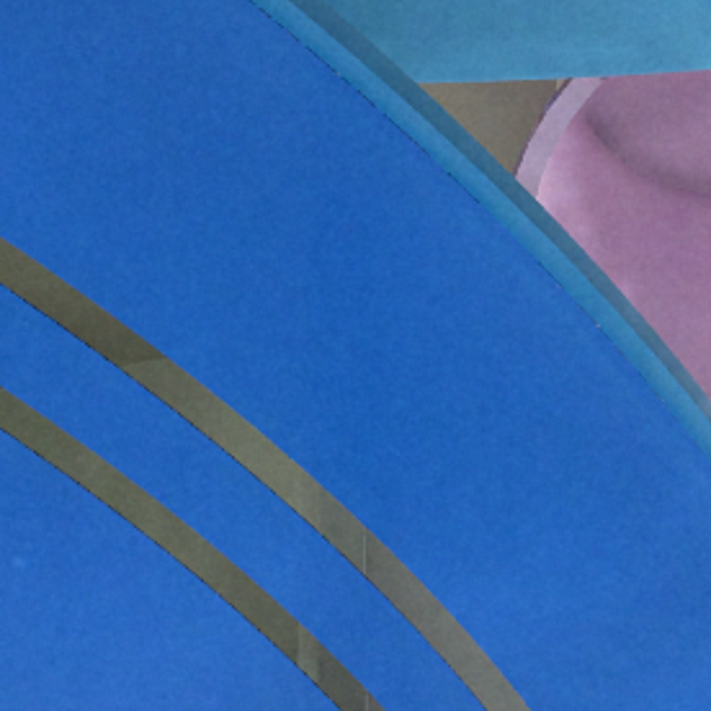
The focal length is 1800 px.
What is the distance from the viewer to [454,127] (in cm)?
22.2

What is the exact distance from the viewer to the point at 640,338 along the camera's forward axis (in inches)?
9.46

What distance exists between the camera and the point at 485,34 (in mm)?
562

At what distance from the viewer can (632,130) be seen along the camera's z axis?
1.163m

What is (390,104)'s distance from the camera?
0.214m
